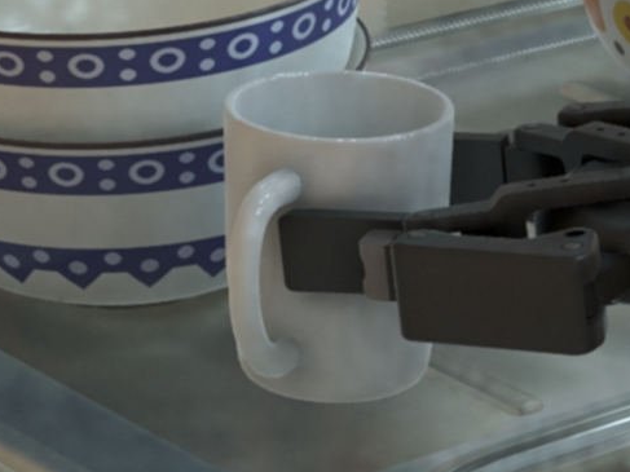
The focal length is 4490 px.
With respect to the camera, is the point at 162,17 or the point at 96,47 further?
the point at 162,17

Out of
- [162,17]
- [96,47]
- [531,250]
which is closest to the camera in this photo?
[531,250]

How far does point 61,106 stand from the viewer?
1.29 metres

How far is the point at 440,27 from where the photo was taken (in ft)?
5.27

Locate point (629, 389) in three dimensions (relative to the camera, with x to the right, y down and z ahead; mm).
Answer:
(91, 45, 1306)

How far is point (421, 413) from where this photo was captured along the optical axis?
1.29 metres

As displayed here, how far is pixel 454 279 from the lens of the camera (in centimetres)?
117.1

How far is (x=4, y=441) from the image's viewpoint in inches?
49.01

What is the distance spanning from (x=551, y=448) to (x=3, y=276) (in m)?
0.18

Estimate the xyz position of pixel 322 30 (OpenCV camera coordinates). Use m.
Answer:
(0.002, -0.060, 1.315)

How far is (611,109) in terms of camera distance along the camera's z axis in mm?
1272

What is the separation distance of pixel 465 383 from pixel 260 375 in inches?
3.04

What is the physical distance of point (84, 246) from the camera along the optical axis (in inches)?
51.50

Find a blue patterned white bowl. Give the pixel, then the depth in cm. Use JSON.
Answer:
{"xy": [31, 229], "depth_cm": 130.9}

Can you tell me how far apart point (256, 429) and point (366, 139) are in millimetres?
103

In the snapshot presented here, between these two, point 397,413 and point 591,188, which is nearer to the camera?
point 591,188

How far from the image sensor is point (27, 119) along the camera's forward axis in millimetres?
1294

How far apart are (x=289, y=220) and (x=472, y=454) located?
0.09 m
